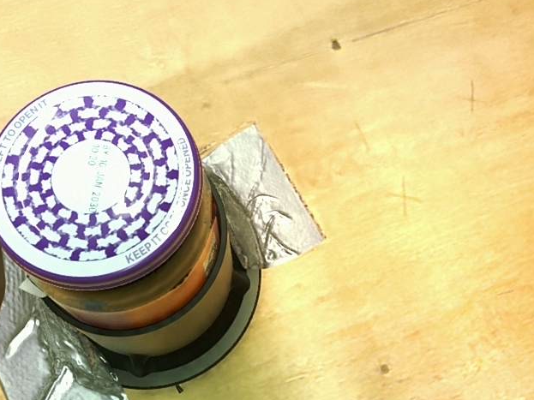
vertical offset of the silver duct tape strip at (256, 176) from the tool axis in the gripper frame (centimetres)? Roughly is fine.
8 down
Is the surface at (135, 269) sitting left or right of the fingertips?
left
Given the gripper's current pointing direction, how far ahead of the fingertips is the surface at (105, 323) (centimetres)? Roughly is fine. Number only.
12
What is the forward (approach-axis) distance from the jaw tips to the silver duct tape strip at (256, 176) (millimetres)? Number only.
231
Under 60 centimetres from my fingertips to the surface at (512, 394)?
Yep
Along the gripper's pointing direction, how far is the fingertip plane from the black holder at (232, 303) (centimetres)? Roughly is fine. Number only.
18
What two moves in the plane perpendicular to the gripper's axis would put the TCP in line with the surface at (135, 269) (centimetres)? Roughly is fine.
4 left; 5 down
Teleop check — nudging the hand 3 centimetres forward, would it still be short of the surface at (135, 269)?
Yep
